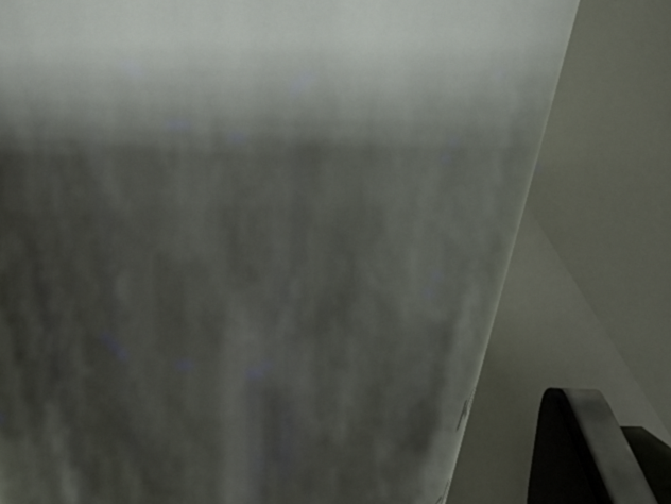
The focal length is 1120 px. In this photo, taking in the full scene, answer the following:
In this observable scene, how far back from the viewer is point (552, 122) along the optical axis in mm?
305

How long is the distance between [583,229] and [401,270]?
0.583 feet

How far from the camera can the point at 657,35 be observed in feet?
0.77

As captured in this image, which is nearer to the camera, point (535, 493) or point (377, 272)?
point (377, 272)

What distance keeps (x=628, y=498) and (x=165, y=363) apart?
0.05 metres

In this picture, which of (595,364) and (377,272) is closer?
(377,272)

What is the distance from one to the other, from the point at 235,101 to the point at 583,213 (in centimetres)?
19.9

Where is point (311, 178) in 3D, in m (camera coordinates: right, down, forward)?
(-0.002, -0.007, 0.102)

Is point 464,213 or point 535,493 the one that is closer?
point 464,213

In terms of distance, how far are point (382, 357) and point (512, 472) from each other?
0.11 m

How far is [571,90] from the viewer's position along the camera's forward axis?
289 millimetres

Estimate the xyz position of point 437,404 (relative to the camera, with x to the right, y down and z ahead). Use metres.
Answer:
(0.012, 0.018, 0.131)

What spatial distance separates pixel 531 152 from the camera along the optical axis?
0.405 ft

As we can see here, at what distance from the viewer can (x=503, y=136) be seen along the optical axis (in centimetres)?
11.4

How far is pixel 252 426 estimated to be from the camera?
11.7 cm

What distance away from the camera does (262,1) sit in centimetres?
9.1

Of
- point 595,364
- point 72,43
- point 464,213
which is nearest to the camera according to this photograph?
point 72,43

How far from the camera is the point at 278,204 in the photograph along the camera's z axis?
102 millimetres

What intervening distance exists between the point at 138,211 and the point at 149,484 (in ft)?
0.12

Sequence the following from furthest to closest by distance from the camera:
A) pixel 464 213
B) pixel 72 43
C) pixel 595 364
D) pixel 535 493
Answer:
1. pixel 595 364
2. pixel 535 493
3. pixel 464 213
4. pixel 72 43

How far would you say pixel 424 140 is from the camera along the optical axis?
0.10 metres

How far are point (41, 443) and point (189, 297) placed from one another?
0.100ft

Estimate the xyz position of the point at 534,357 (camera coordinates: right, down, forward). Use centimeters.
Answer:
(4.5, 2.4, 25.6)
